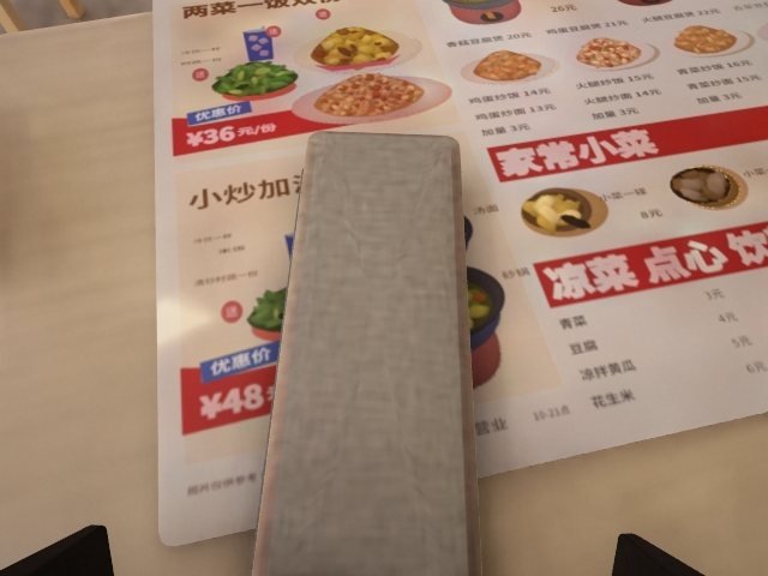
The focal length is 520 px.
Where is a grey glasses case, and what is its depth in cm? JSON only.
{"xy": [361, 282], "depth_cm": 16.6}
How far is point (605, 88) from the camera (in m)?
0.25
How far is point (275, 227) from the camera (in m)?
0.21
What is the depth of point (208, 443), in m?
0.17
